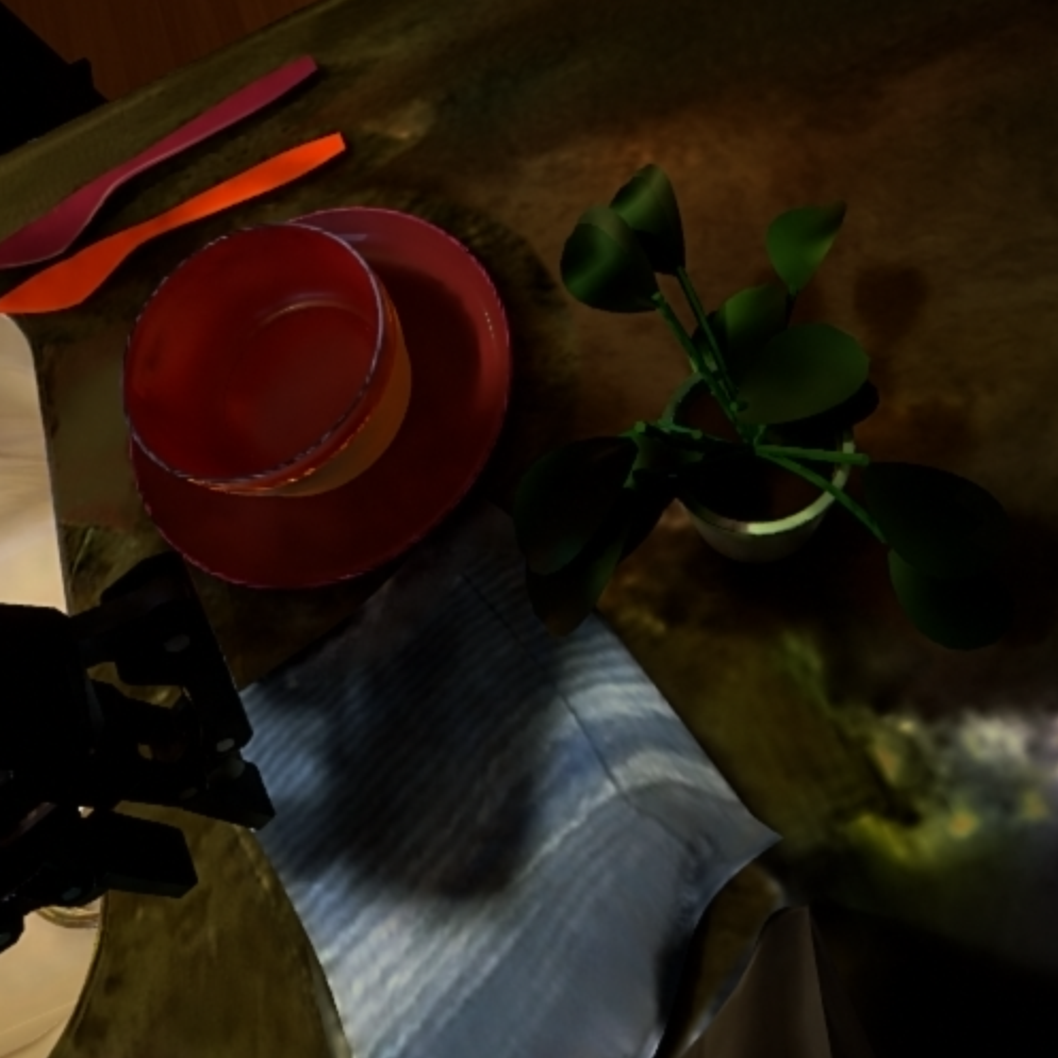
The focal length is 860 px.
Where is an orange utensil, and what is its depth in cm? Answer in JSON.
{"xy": [67, 286], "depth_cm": 47.1}
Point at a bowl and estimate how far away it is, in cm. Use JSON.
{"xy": [288, 318], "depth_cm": 41.7}
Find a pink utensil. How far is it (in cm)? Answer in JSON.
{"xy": [58, 224], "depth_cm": 48.7}
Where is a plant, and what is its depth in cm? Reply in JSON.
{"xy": [720, 448], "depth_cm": 26.7}
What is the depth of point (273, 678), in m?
0.372
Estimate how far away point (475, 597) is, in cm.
36.1
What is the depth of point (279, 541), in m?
0.392
